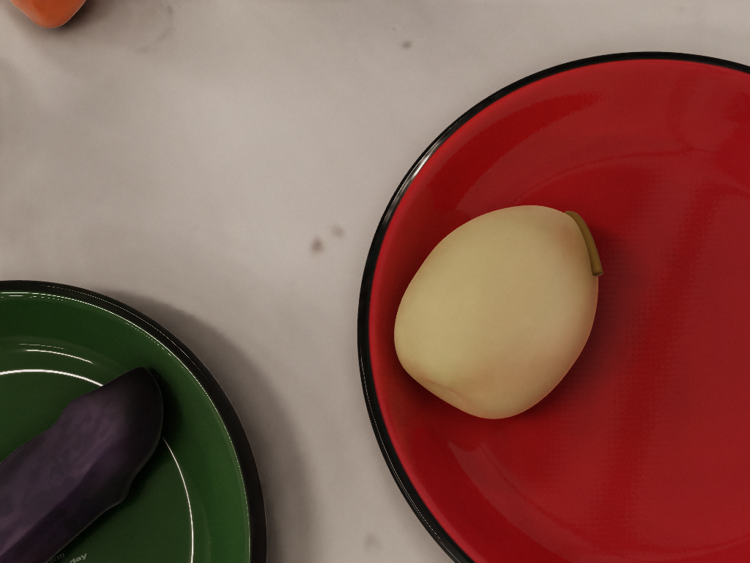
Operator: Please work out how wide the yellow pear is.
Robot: approx. 6.8 centimetres
